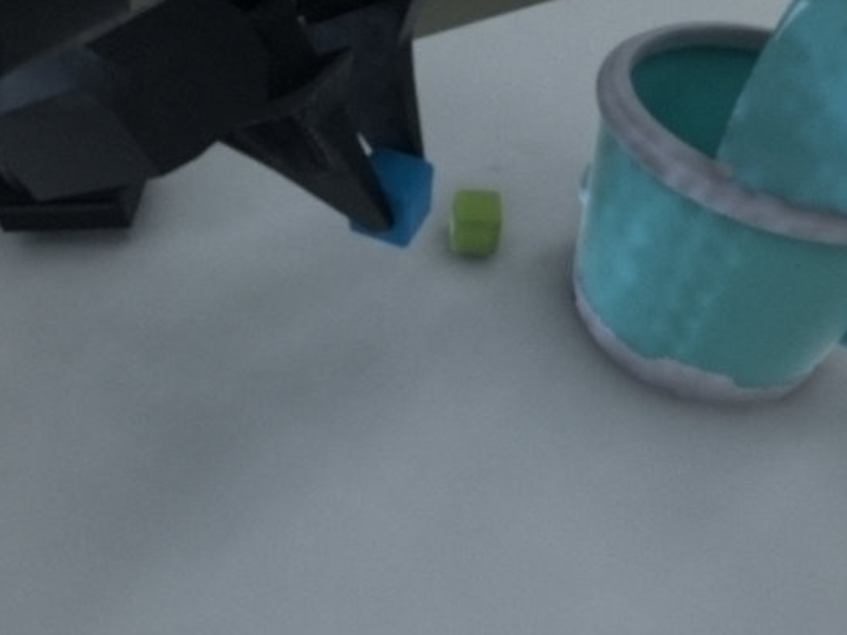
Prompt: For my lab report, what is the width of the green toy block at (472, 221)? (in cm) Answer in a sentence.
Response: The true width of the green toy block at (472, 221) is 2.7 centimetres.

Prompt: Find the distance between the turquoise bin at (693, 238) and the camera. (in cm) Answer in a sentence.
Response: From where the picture was taken, the turquoise bin at (693, 238) is about 22.6 centimetres away.

